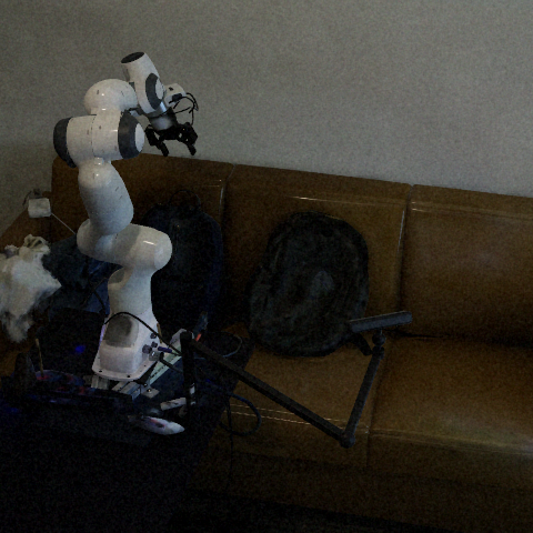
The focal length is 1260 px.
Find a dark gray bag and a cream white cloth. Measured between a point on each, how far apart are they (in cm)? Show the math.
Dark gray bag: at (320, 250), depth ≈ 398.7 cm
Cream white cloth: at (20, 264), depth ≈ 389.9 cm
Offset across the image ≈ 92.7 cm
Depth offset = 398.7 - 389.9 = 8.8 cm
Straight-line distance = sqrt(offset across the image^2 + depth offset^2) = sqrt(92.7^2 + 8.8^2) = 93.1 cm
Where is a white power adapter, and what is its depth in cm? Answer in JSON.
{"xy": [34, 208], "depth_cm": 414.4}
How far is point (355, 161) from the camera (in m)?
4.060
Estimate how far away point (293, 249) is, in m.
3.988
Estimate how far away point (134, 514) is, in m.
3.013
